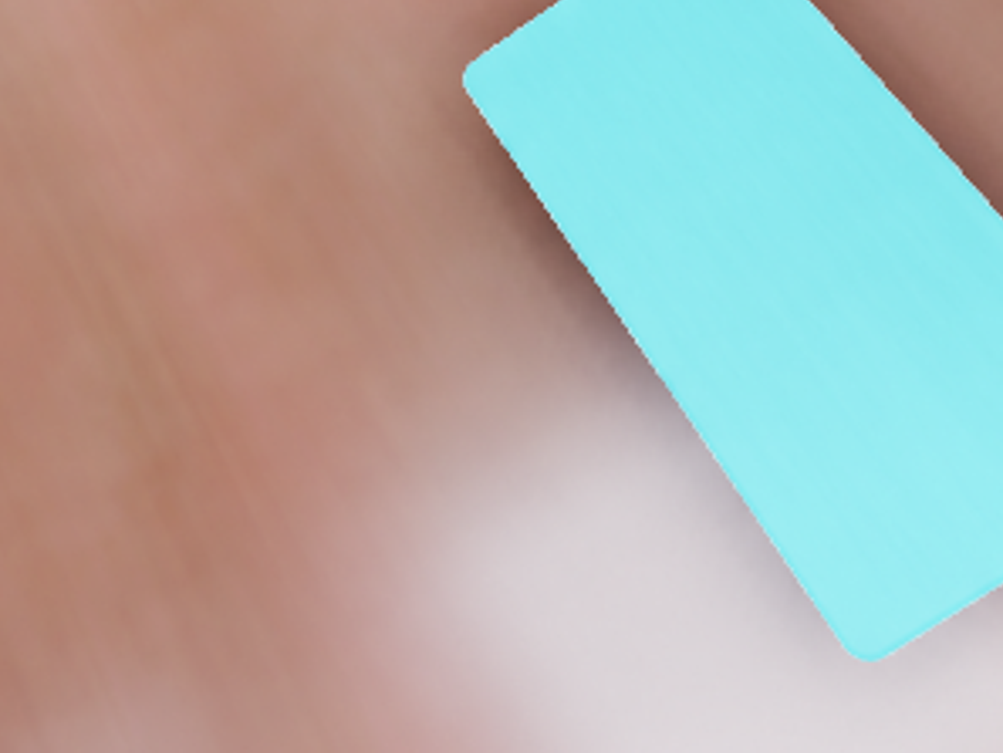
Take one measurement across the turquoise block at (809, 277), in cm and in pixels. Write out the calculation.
Physical size ≈ 2.8 cm
Endpoints: (662, 379), (961, 173)
Size in pixels = sqrt((961 - 662)^2 + (379 - 173)^2) = 363 px
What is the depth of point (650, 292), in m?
0.078
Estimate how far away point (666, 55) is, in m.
0.083
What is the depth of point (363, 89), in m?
0.107
